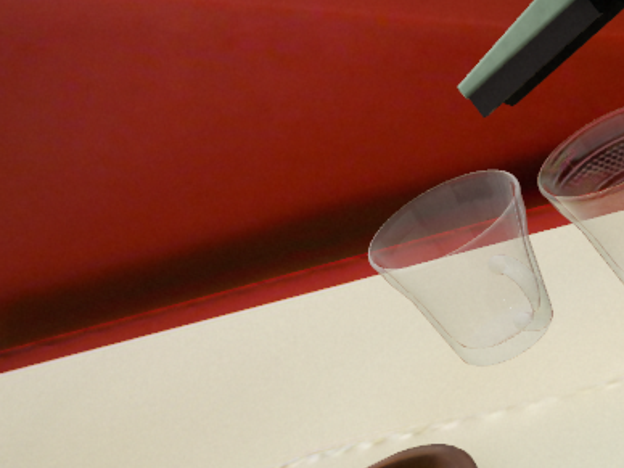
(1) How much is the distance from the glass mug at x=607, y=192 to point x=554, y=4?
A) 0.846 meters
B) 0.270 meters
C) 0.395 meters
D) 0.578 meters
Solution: C
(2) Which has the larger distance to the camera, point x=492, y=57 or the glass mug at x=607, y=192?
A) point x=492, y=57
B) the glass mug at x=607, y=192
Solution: B
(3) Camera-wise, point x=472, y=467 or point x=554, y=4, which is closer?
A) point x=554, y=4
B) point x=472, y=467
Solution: A
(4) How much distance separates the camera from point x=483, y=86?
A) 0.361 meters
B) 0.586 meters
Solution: B
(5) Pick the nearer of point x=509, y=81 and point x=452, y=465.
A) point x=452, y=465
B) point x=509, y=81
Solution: B
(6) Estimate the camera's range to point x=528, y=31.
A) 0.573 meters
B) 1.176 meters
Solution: A
